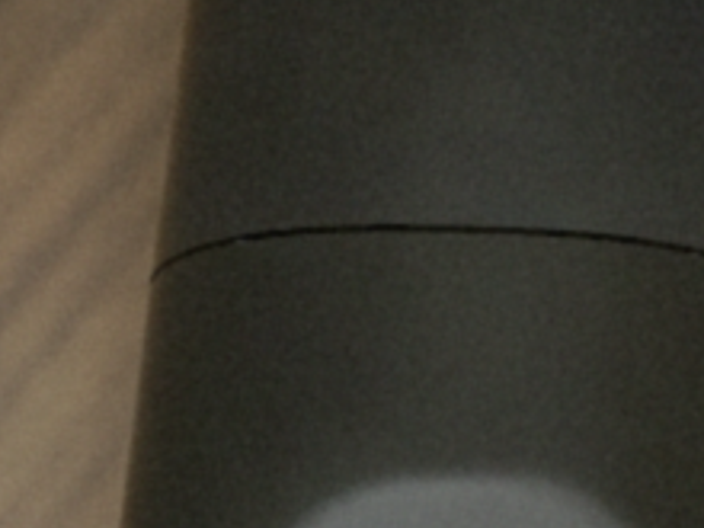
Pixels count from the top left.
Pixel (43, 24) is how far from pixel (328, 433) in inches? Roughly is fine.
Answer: 2 inches
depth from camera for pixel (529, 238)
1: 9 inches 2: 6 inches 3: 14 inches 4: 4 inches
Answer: 4
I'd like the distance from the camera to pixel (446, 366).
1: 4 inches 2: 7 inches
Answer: 1
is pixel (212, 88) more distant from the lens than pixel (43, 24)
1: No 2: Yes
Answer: 1
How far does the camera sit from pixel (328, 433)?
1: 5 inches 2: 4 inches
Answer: 2
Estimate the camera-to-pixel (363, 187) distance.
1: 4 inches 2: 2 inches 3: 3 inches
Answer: 1
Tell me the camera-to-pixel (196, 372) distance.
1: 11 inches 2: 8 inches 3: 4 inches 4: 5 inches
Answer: 3
